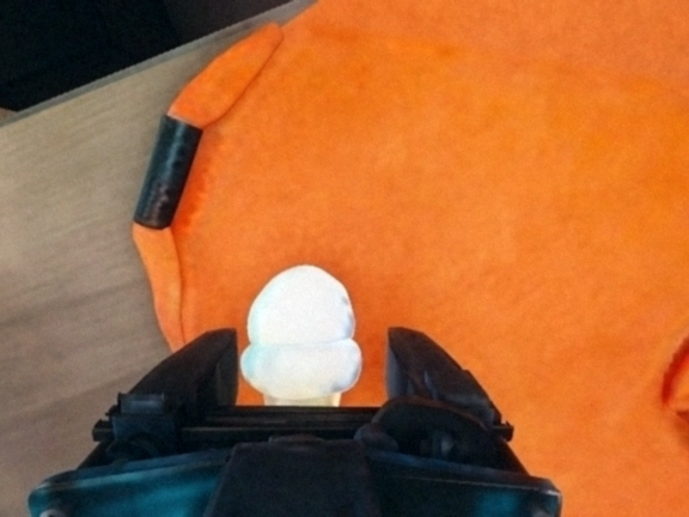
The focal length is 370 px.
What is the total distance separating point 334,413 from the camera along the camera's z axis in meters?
0.095

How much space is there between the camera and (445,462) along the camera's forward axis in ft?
0.243

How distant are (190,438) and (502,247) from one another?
127 millimetres

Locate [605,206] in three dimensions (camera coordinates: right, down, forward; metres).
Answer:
(0.101, -0.020, 0.150)

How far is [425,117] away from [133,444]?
0.134 meters

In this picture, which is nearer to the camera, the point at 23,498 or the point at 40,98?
the point at 23,498

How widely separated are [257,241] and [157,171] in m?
0.043

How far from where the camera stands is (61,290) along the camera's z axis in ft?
0.480

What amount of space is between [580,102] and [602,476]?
16.3 centimetres

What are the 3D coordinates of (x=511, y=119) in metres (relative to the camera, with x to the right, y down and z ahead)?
(0.061, -0.052, 0.141)

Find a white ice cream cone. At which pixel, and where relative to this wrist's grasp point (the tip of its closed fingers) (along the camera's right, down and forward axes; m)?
(286, 353), offset (-0.006, -0.006, -0.021)

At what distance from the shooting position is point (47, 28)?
37.0cm

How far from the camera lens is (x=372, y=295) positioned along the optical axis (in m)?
0.151

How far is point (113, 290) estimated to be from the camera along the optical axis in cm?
14.8

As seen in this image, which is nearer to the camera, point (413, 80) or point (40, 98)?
point (413, 80)

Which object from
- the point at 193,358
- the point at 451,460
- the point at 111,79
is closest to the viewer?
the point at 451,460

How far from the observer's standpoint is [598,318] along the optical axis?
15.9cm

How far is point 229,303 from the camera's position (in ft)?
0.486
